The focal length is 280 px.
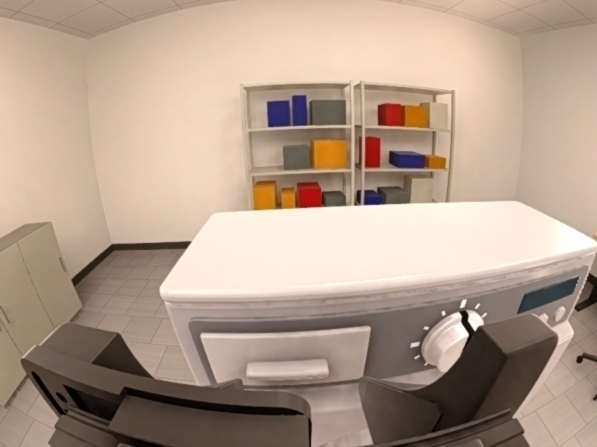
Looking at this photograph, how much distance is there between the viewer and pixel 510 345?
0.038 metres

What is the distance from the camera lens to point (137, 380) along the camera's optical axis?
0.034 meters

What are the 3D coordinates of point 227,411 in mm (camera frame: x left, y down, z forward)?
(10, 27, 33)

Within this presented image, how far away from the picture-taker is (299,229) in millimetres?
213

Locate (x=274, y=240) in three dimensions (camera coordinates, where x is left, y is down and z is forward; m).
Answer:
(0.017, 0.012, 0.194)

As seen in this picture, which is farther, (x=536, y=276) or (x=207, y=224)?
(x=207, y=224)

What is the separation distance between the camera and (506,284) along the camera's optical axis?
14.8 centimetres

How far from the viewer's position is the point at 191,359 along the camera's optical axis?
15.7 cm

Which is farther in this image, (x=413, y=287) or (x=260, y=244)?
(x=260, y=244)

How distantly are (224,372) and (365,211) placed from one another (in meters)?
0.179

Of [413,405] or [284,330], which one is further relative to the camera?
[284,330]

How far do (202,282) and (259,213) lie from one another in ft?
0.384

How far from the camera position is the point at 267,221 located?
23.2 cm

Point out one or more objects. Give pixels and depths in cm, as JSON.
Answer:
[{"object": "washing machine soap drawer", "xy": [244, 354], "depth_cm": 14.6}]

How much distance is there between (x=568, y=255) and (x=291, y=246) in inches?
8.86

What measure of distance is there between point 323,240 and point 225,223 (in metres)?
0.092

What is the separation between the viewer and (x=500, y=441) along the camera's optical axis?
2.5 centimetres

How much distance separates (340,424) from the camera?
0.166 m
